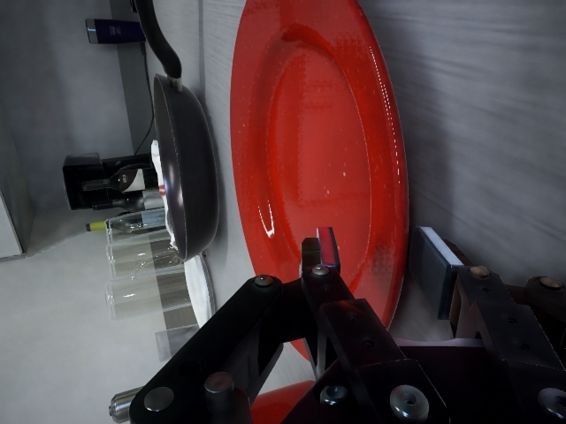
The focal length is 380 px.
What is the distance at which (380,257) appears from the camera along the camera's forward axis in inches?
6.59

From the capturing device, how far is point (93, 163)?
1.30m

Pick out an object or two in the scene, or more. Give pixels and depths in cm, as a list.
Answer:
- dark blue flask (106, 34): 125.1 cm
- wine bottle (142, 179): 124.6 cm
- black frying pan (188, 162): 50.2 cm

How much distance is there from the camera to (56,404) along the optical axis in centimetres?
83.4

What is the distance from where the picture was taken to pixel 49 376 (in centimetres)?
89.1

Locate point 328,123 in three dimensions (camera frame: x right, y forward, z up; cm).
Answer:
(2.7, 22.6, 5.3)

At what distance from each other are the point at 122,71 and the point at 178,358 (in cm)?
154.0

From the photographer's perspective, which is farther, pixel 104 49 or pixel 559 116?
pixel 104 49

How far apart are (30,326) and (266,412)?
3.317 ft

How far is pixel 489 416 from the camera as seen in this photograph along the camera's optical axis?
0.241 ft

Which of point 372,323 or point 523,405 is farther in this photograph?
point 372,323

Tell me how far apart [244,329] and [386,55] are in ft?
0.46

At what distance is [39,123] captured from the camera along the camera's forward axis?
139.7 centimetres

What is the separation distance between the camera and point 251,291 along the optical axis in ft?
0.37

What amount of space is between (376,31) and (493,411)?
6.39 inches

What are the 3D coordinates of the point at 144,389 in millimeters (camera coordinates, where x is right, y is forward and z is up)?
(-29, 79, -37)

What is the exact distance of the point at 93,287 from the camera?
116.0cm

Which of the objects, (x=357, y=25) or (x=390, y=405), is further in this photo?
(x=357, y=25)
